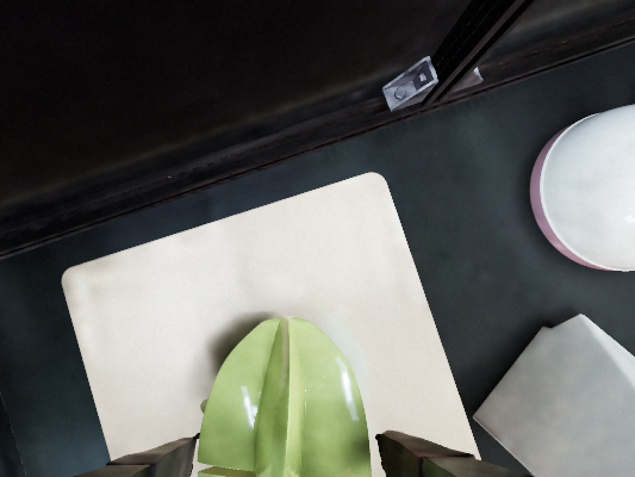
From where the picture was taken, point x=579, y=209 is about 21.8 cm away.
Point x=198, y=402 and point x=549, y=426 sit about 20.4 cm from each other.
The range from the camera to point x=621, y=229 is 20.7 cm.
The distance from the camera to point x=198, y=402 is 12.0 cm.
